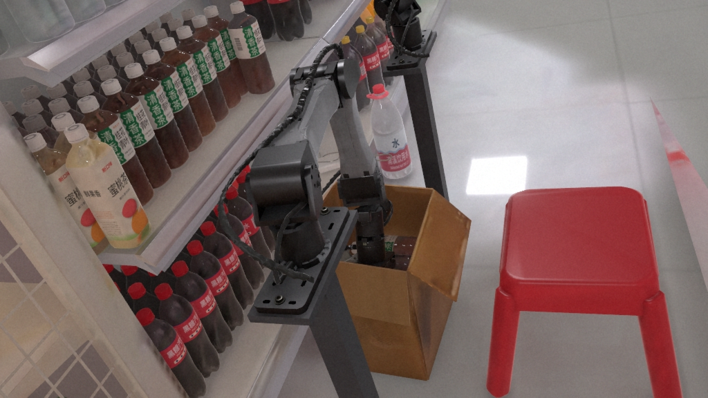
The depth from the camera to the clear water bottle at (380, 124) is one hundred seventy-two centimetres.
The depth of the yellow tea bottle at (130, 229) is eighty-seven centimetres.
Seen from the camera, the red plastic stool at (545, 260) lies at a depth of ninety-nine centimetres.
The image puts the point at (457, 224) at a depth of one hundred seventeen centimetres.
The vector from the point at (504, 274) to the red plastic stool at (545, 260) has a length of seven centimetres.
